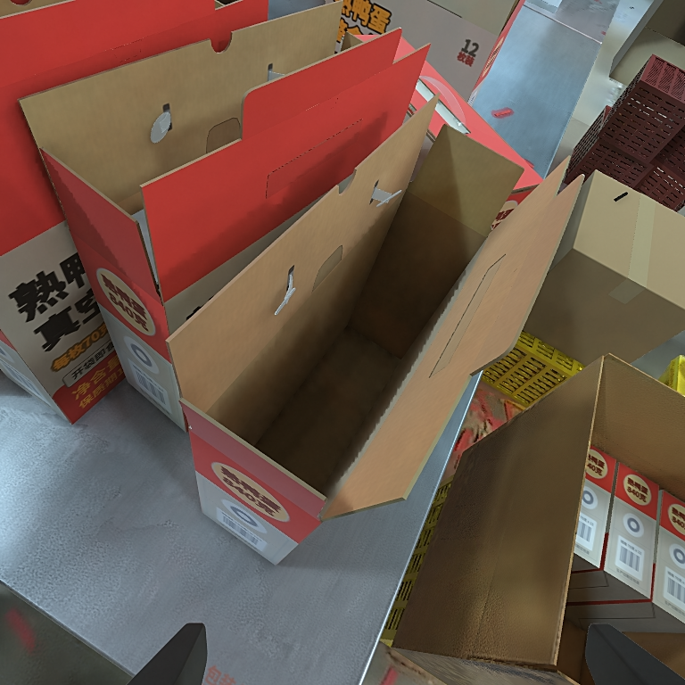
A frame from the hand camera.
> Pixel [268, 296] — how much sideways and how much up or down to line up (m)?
0.051 metres to the left; 0.064 metres up
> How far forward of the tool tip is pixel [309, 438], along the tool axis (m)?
0.357 metres
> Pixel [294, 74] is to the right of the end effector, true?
no
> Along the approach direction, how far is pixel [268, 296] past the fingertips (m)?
0.145 metres
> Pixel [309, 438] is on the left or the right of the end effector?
left
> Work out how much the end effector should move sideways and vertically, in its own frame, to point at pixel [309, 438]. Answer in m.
0.049 metres to the left; 0.111 metres down
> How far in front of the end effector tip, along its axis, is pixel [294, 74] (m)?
0.169 metres
